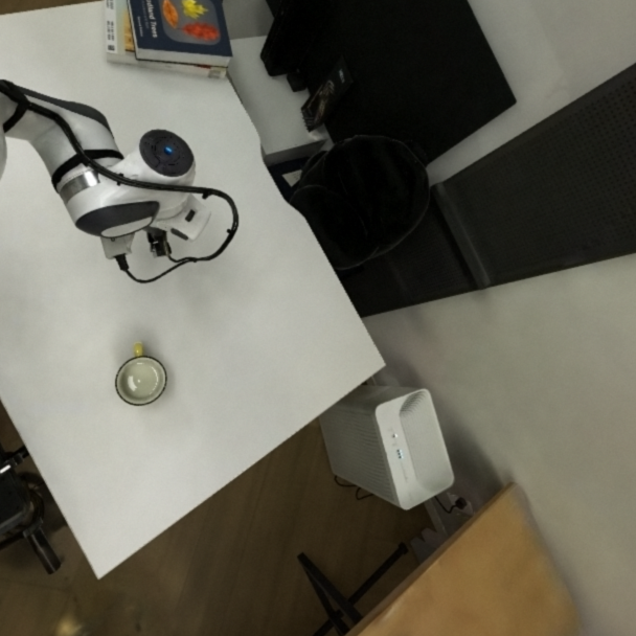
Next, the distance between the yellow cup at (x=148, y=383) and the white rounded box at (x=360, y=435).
86.4 centimeters.
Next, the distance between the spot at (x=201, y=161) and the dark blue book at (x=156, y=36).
30.9 centimeters.
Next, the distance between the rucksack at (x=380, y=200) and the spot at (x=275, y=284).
35.5 centimeters.
